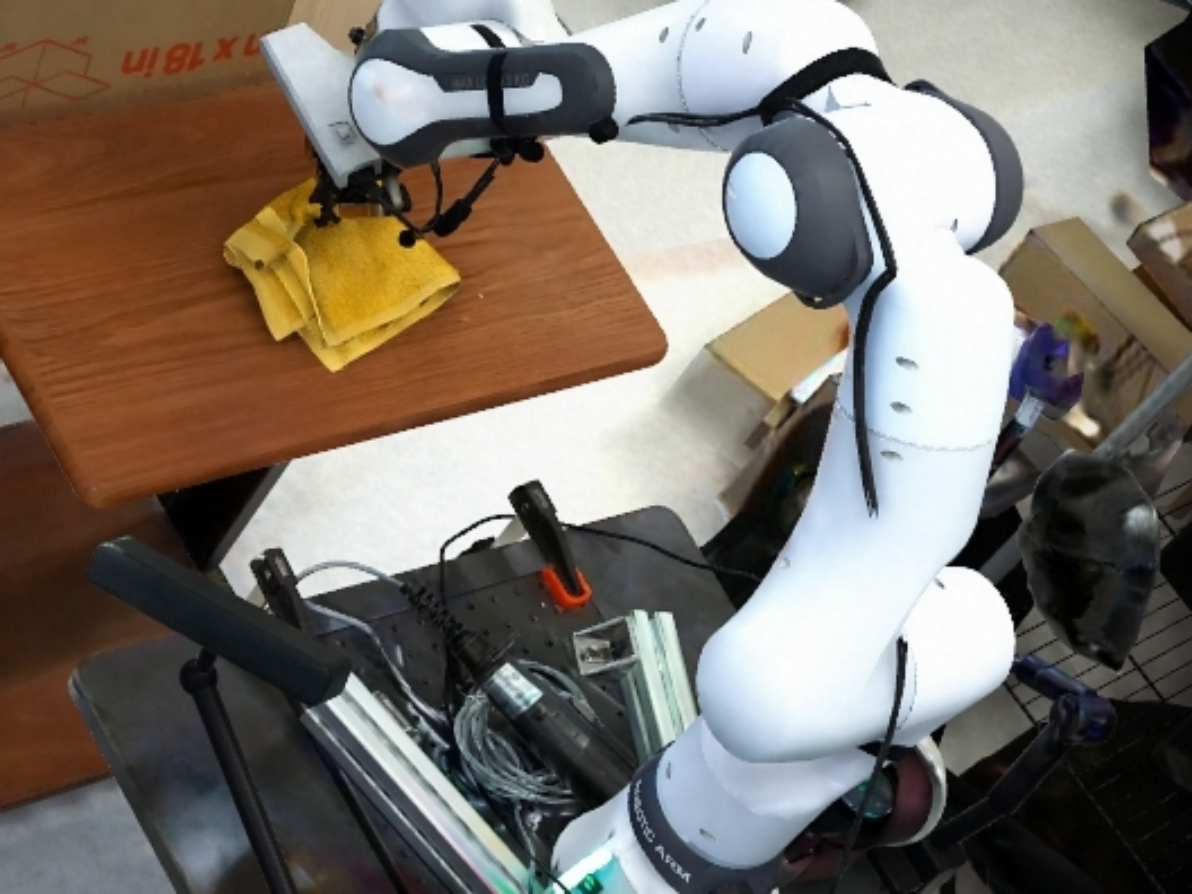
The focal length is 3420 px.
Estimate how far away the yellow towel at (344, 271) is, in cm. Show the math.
Physical size: about 14.4 cm
Opposite edges: (291, 190), (388, 338)
Size in the image = sqrt((388 - 291)^2 + (338 - 190)^2) = 177 px
Distance = focal length * physical size / size in the image = 3420 * 14.4 / 177 = 278.2 cm
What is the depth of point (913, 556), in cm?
224.1
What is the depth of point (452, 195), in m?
2.921
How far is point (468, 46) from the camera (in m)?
2.459
